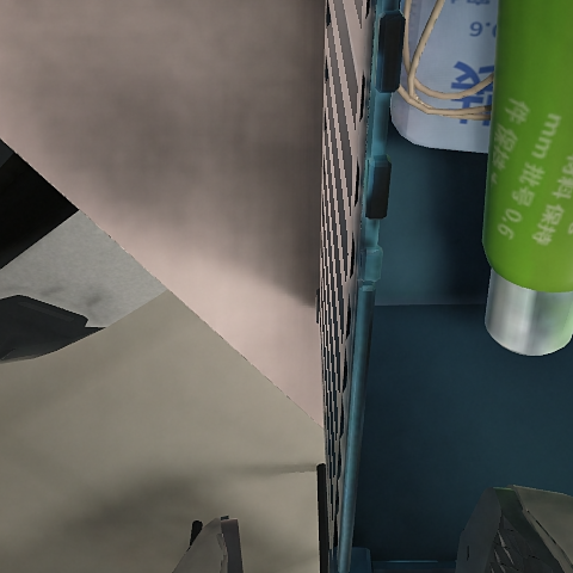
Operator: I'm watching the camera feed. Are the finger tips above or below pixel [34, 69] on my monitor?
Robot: In the picture, the finger tips are below pixel [34, 69].
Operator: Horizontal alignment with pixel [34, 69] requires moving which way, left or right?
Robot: From the hand's current position, pixel [34, 69] is to the left.
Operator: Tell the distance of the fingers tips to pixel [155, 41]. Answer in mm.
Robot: The gap between the jaw tips and pixel [155, 41] is about 114 millimetres.
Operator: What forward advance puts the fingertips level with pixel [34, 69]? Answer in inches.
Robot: The forward distance from the fingertips along the approach axis to pixel [34, 69] is 3.8 inches.
